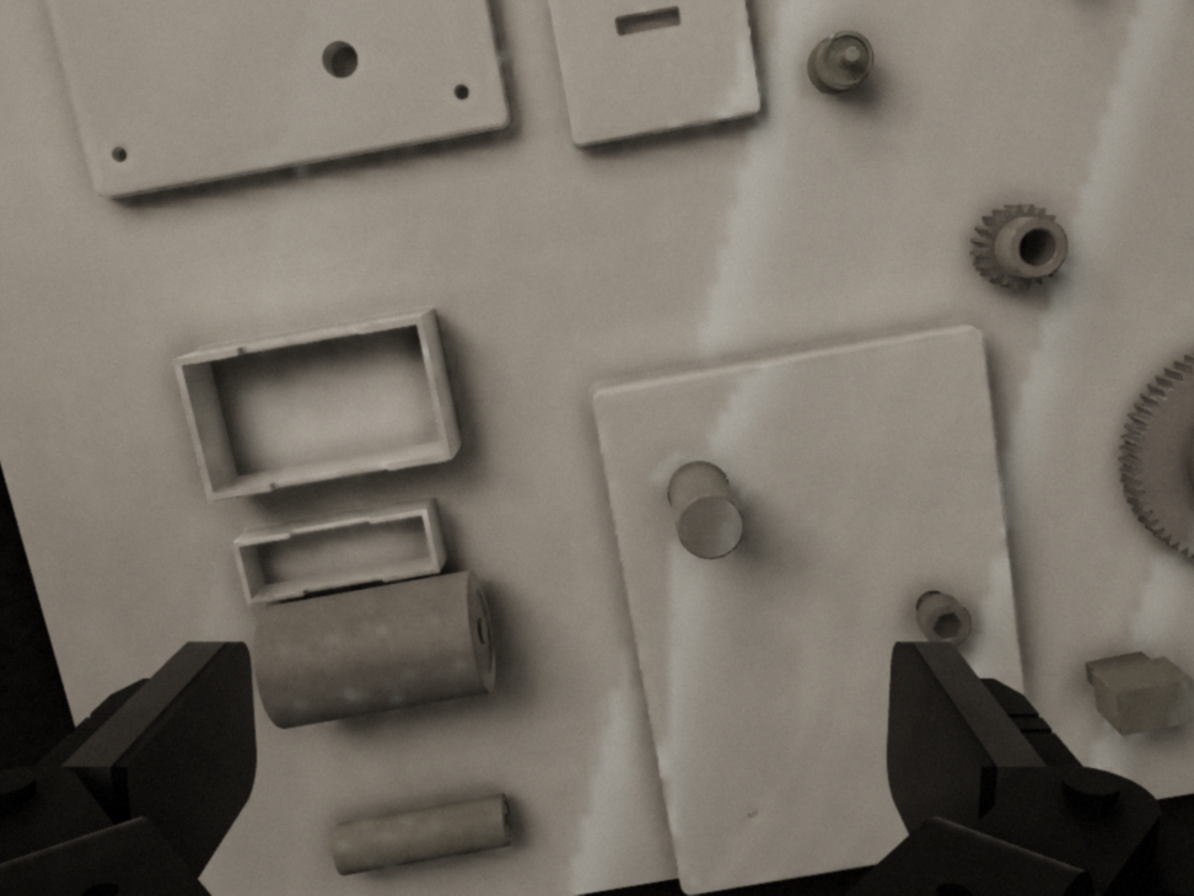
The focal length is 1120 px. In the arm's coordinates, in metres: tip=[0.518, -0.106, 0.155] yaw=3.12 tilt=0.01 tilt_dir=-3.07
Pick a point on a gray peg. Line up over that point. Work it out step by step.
Gray peg: pixel (693, 499)
Going straight down, the gripper lands at: (591, 451)
Offset right in the picture ~ 0.025 m
Offset up in the picture ~ -0.001 m
Picture right, in the arm's axes = (cos(yaw), sin(yaw)) = (cos(3.12), sin(3.12)) = (-1.000, 0.022)
Picture up, in the arm's axes = (-sin(yaw), cos(yaw)) = (-0.022, -1.000)
Move = offset right * picture right + offset up * picture up = 0.025 * (-1.000, 0.022) + (-0.001) * (-0.022, -1.000) = (-0.025, 0.002) m
Goal = tip + move = (0.518, -0.106) + (-0.025, 0.002) = (0.493, -0.104) m
Distance to move = sqrt((-0.025)**2 + 0.002**2) = 0.025 m
Lined up before the move (within 0.02 m)? 0.025 >= 0.02, so no
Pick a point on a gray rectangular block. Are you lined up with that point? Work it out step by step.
Gray rectangular block: pixel (1138, 688)
Going straight down, the gripper lands at: (591, 451)
Offset right in the picture ~ 0.147 m
Offset up in the picture ~ -0.060 m
Picture right, in the arm's axes = (cos(yaw), sin(yaw)) = (cos(3.12), sin(3.12)) = (-1.000, 0.022)
Picture up, in the arm's axes = (-sin(yaw), cos(yaw)) = (-0.022, -1.000)
Move = offset right * picture right + offset up * picture up = 0.147 * (-1.000, 0.022) + (-0.060) * (-0.022, -1.000) = (-0.146, 0.063) m
Goal = tip + move = (0.518, -0.106) + (-0.146, 0.063) = (0.372, -0.043) m
Distance to move = sqrt((-0.146)**2 + 0.063**2) = 0.159 m
Lined up (within 0.02 m)? 0.159 >= 0.02, so no
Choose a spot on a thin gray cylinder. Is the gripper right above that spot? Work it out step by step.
Thin gray cylinder: pixel (351, 838)
Going straight down, the gripper lands at: (591, 451)
Offset right in the picture ~ -0.070 m
Offset up in the picture ~ -0.111 m
Picture right, in the arm's axes = (cos(yaw), sin(yaw)) = (cos(3.12), sin(3.12)) = (-1.000, 0.022)
Picture up, in the arm's axes = (-sin(yaw), cos(yaw)) = (-0.022, -1.000)
Move = offset right * picture right + offset up * picture up = -0.070 * (-1.000, 0.022) + (-0.111) * (-0.022, -1.000) = (0.072, 0.109) m
Goal = tip + move = (0.518, -0.106) + (0.072, 0.109) = (0.590, 0.003) m
Distance to move = sqrt(0.072**2 + 0.109**2) = 0.131 m
Lined up (within 0.02 m)? 0.131 >= 0.02, so no
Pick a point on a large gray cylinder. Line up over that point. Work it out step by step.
Large gray cylinder: pixel (318, 642)
Going straight down, the gripper lands at: (591, 451)
Offset right in the picture ~ -0.071 m
Offset up in the picture ~ -0.044 m
Picture right, in the arm's axes = (cos(yaw), sin(yaw)) = (cos(3.12), sin(3.12)) = (-1.000, 0.022)
Picture up, in the arm's axes = (-sin(yaw), cos(yaw)) = (-0.022, -1.000)
Move = offset right * picture right + offset up * picture up = -0.071 * (-1.000, 0.022) + (-0.044) * (-0.022, -1.000) = (0.072, 0.042) m
Goal = tip + move = (0.518, -0.106) + (0.072, 0.042) = (0.590, -0.064) m
Distance to move = sqrt(0.072**2 + 0.042**2) = 0.083 m
Lined up before the move (within 0.02 m)? 0.083 >= 0.02, so no
